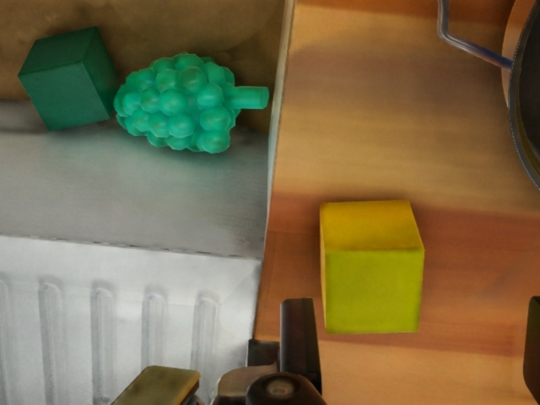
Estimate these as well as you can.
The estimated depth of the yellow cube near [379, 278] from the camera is 20.9 centimeters.
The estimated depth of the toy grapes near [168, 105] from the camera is 28.3 centimeters.
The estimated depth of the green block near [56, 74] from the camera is 28.6 centimeters.
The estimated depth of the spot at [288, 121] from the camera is 21.6 centimeters.
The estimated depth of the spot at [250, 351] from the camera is 25.5 centimeters.
